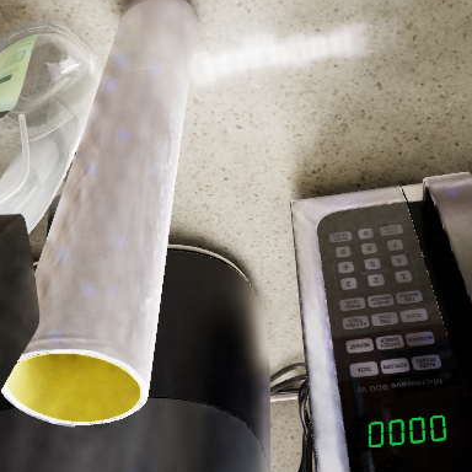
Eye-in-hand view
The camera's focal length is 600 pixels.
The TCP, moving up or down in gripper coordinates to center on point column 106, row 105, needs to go 1.9 cm down.
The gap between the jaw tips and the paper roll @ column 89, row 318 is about 10.5 cm.
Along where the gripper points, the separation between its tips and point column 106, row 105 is 19.0 cm.
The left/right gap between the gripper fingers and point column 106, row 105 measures 7.5 cm to the left.
